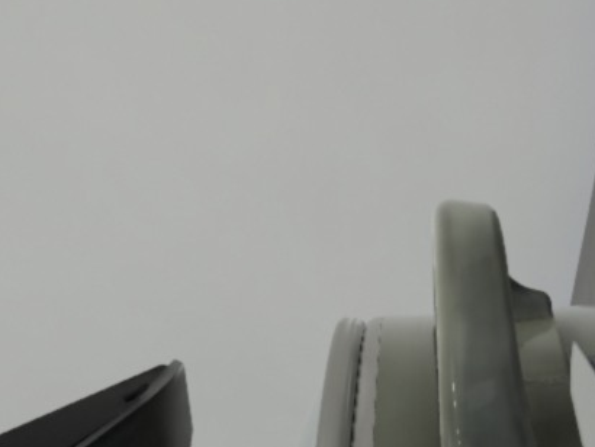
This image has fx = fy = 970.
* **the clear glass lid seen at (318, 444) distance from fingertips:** 5 cm.
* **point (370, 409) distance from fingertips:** 5 cm.
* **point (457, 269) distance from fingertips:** 3 cm.
